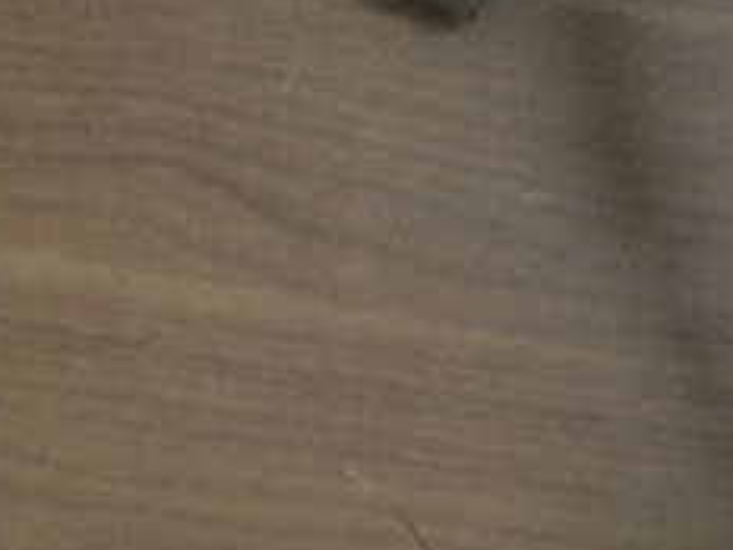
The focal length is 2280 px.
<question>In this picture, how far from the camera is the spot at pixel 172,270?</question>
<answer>Judging by eye, the spot at pixel 172,270 is 70.1cm from the camera.</answer>
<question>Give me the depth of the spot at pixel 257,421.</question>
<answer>From the lens, the spot at pixel 257,421 is about 69.6cm away.</answer>
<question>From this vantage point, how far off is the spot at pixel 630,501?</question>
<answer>From the viewpoint of this photo, the spot at pixel 630,501 is 68.7cm away.</answer>
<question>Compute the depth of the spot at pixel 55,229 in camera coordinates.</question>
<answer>The distance between the camera and the spot at pixel 55,229 comes out to 70.4cm.</answer>
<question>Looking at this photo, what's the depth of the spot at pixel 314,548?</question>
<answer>From the viewpoint of this photo, the spot at pixel 314,548 is 69.3cm away.</answer>
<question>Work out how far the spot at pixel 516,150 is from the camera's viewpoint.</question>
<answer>From where the picture was taken, the spot at pixel 516,150 is about 69.5cm away.</answer>
